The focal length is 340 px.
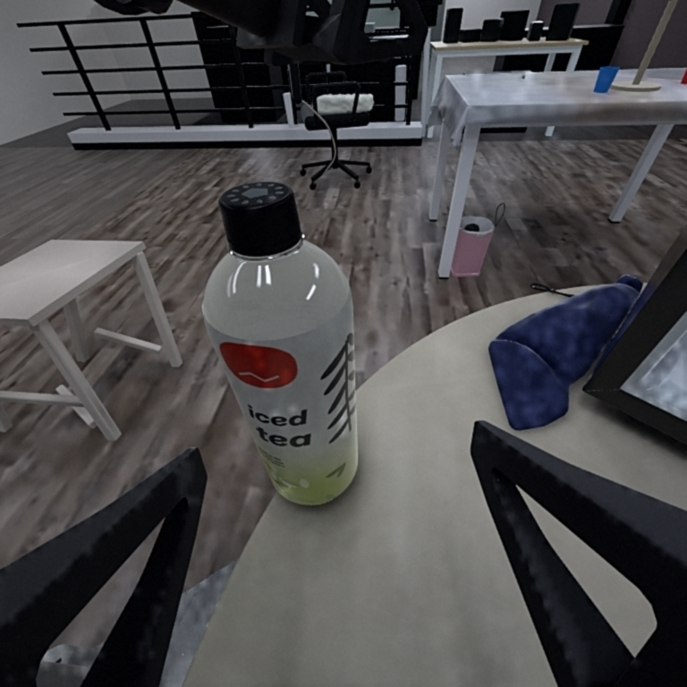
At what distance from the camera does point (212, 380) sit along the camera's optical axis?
1.32 meters

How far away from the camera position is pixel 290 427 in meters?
0.18

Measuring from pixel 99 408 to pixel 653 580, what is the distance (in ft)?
4.35

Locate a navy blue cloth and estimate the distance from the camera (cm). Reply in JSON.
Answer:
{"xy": [518, 352], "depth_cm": 34.2}

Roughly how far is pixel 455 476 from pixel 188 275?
191.1 cm

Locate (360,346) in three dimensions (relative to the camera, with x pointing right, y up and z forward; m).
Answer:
(0.070, -0.013, 1.421)

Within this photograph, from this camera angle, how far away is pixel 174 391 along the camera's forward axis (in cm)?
128.7

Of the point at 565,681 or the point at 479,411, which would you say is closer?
the point at 565,681

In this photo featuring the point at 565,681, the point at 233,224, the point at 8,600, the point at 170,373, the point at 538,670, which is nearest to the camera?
the point at 8,600

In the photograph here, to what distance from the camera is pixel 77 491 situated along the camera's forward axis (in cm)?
102.5

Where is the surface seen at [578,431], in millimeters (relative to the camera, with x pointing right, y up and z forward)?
(209, -78, 301)

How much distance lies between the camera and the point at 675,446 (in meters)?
0.29

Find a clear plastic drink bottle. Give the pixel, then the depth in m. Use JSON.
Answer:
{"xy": [290, 367], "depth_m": 0.149}

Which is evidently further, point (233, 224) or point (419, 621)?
point (419, 621)

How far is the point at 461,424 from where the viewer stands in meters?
0.31

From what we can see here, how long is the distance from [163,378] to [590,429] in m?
1.39

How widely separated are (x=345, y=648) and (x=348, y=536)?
6.1 cm

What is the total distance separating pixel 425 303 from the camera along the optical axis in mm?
1610

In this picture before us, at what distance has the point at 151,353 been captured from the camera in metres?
1.44
